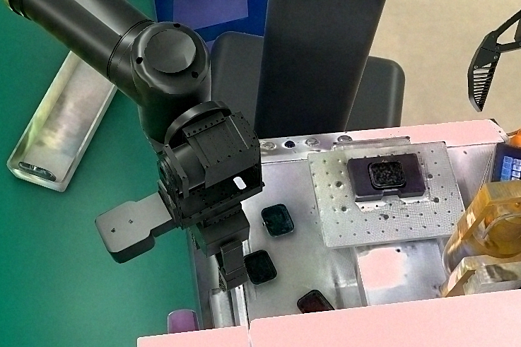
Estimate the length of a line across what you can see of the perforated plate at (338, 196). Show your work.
Physical size ≈ 20.2 cm
Opposite edges: (316, 201), (458, 186)
Size in the image = √((458 − 316)² + (201 − 186)²) = 143 px
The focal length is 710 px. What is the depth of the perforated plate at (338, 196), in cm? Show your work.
Depth = focal length × physical size ÷ size in the image = 710 × 20.2 ÷ 143 = 100.3 cm
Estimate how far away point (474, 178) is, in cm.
105.0
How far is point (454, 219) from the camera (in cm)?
97.2
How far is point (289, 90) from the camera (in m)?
1.275
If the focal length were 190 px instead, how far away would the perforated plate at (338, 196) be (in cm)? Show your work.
Depth = focal length × physical size ÷ size in the image = 190 × 20.2 ÷ 143 = 26.8 cm
